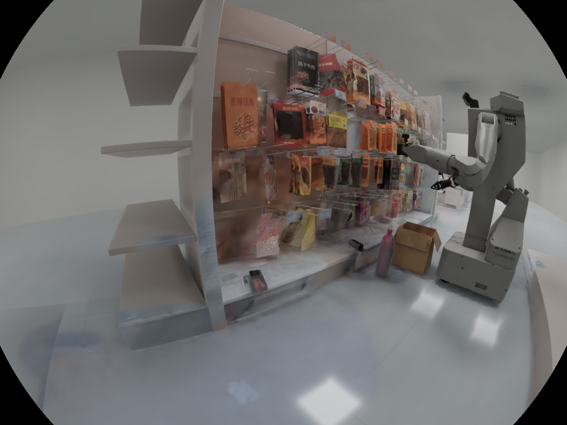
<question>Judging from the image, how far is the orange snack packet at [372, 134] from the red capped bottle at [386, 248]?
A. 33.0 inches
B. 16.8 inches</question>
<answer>A</answer>
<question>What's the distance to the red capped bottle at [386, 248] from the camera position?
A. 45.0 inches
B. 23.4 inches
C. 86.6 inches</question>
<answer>A</answer>
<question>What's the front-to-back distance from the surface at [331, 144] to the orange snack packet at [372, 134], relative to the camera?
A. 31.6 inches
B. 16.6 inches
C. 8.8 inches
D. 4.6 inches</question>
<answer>C</answer>
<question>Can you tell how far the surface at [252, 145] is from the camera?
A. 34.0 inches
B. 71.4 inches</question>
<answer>A</answer>
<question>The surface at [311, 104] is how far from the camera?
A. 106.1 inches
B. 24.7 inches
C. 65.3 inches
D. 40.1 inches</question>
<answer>D</answer>
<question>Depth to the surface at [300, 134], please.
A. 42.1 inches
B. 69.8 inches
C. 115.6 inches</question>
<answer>A</answer>
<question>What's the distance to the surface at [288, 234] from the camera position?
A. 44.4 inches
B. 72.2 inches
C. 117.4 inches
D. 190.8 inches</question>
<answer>A</answer>
